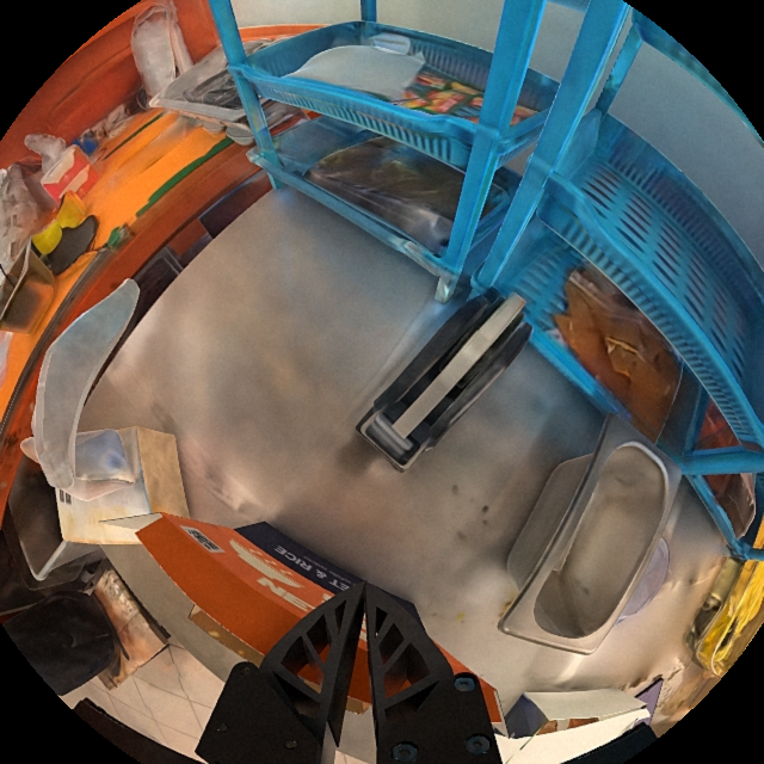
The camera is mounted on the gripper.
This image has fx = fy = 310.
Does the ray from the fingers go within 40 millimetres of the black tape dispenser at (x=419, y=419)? no
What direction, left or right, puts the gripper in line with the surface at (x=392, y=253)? right
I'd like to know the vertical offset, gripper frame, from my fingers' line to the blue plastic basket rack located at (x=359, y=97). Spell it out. up two hundred eighty-five millimetres
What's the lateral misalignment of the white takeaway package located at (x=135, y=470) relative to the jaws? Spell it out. left two hundred nine millimetres
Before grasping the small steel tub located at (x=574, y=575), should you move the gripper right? yes
